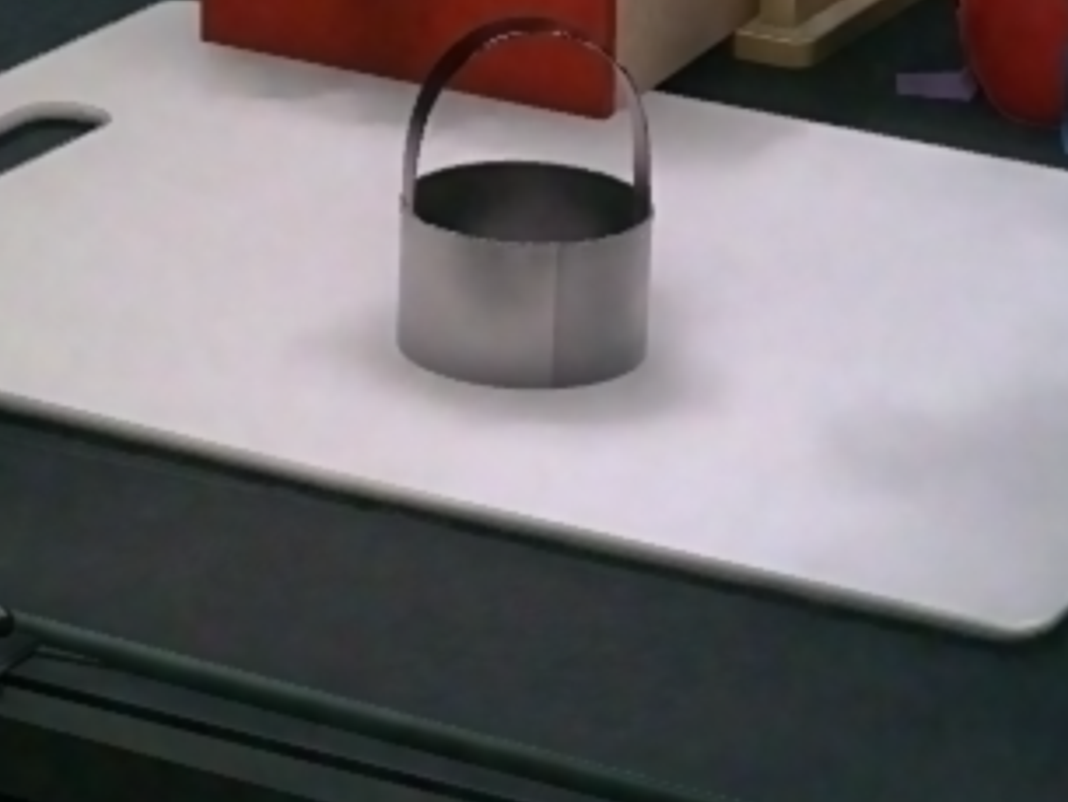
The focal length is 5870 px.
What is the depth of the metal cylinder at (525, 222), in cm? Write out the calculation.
Physical size ≈ 7.9 cm
Opposite edges: (521, 388), (532, 17)
Size in pixels = √((532 − 521)² + (388 − 17)²) = 371 px
Distance = focal length × physical size ÷ size in pixels = 5870 × 7.9 ÷ 371 = 125.0 cm
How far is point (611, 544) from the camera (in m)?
1.182
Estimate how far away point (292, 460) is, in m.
1.216
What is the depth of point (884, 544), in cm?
118.4
